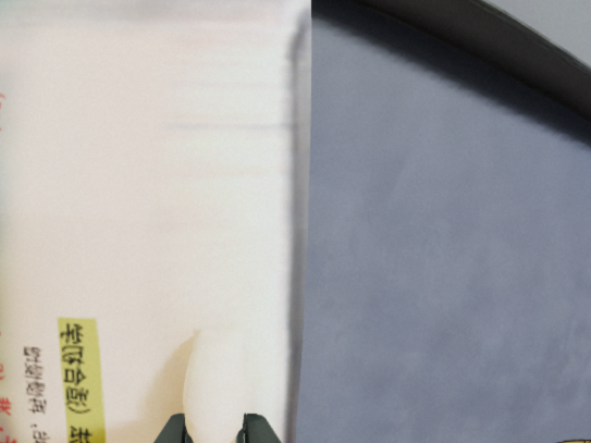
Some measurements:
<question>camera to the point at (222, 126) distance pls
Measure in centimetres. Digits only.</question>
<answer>9.4</answer>
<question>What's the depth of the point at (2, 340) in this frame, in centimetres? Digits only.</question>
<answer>9.1</answer>
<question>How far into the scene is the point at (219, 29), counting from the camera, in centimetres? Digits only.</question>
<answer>9.6</answer>
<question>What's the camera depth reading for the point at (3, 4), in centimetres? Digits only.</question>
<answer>9.2</answer>
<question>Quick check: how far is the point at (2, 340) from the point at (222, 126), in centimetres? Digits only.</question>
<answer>5.5</answer>
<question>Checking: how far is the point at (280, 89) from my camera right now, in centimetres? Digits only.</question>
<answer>9.7</answer>
